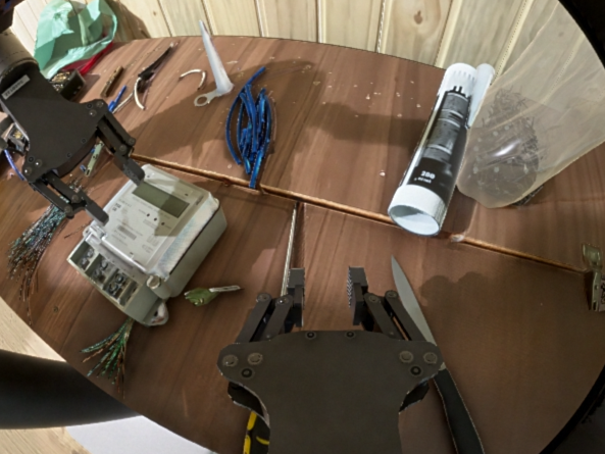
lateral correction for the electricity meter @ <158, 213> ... left
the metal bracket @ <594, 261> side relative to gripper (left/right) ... right
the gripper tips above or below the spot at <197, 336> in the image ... above
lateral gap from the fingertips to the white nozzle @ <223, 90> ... 124 millimeters left
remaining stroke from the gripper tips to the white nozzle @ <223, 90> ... 252 millimeters
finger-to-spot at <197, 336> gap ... 135 millimeters
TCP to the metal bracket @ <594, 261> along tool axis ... 61 millimeters
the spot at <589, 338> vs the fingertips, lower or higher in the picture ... lower
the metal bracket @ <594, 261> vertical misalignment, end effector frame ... 56 millimeters down
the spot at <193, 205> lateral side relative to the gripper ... left
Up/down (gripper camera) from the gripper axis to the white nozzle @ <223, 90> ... up
